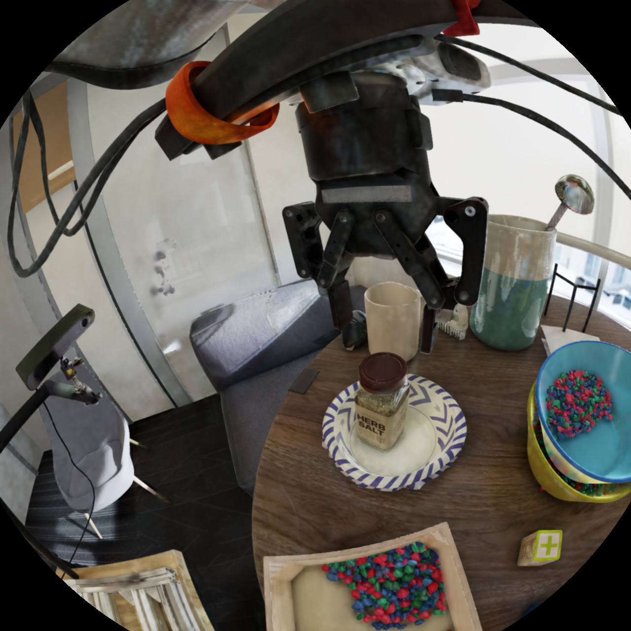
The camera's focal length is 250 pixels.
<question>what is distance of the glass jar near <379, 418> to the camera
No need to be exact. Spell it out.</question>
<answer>twenty-one centimetres</answer>
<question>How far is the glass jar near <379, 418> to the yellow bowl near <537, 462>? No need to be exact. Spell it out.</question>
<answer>sixteen centimetres</answer>
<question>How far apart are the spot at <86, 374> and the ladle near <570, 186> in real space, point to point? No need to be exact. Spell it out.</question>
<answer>two hundred eight centimetres</answer>
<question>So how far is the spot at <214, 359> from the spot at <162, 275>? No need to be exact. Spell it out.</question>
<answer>sixty-three centimetres</answer>
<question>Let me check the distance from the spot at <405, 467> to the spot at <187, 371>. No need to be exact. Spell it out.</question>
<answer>one hundred seventy-eight centimetres</answer>
